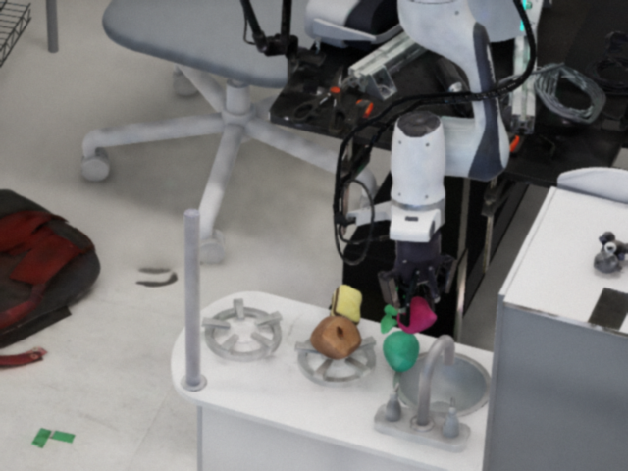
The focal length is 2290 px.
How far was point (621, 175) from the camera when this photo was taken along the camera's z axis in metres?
3.586

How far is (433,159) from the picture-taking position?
3604mm

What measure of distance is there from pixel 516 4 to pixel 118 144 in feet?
4.948

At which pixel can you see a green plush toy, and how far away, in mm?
(403,356), 3819 mm

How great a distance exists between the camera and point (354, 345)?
382.1cm

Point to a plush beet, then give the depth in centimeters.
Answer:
(417,315), 373.4 centimeters

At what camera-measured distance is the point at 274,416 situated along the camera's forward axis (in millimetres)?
3754

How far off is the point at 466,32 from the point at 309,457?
0.749 metres

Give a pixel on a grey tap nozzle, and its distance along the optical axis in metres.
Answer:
(448, 360), 3.722 metres

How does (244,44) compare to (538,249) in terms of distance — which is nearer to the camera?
(538,249)

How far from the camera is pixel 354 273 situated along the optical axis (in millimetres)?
4632

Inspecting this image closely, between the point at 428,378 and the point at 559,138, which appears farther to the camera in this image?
the point at 559,138

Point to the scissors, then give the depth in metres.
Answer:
(338, 85), 4.049 metres

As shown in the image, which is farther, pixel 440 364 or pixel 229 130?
pixel 229 130

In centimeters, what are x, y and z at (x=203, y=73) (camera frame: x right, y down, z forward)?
(-24.5, -36.1, 509.0)

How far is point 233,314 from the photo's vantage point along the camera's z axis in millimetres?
3943

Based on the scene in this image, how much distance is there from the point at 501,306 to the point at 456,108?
64.7 centimetres

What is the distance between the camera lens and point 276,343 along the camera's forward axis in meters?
3.880

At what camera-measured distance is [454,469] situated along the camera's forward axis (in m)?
3.667

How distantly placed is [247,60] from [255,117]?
1.242ft

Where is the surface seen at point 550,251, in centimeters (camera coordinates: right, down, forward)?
(36.3, 2.5, 350.3)
